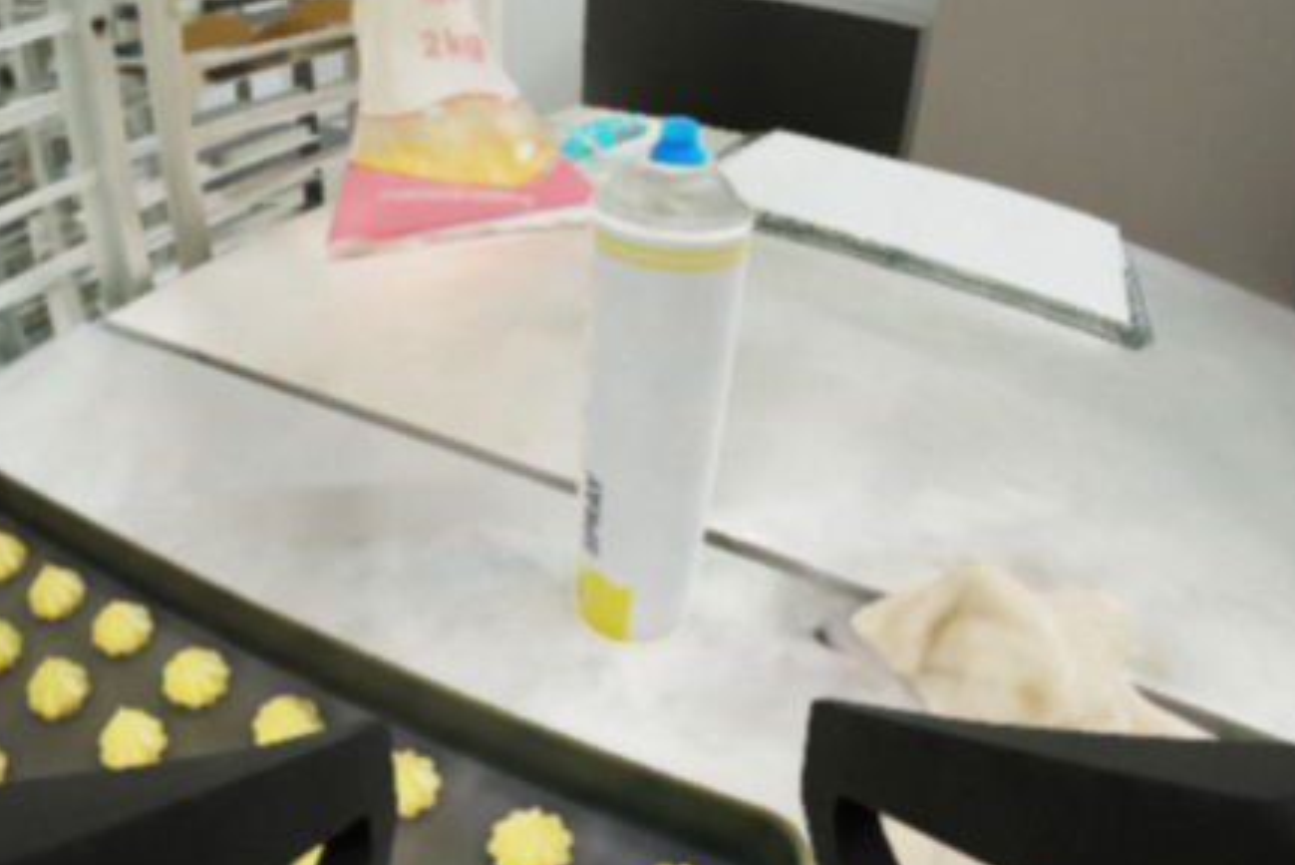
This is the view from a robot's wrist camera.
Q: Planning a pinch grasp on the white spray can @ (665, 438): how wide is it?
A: 6.2cm
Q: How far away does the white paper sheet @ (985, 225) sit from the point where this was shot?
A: 94.8cm
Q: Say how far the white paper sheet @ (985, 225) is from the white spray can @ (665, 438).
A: 83.1cm
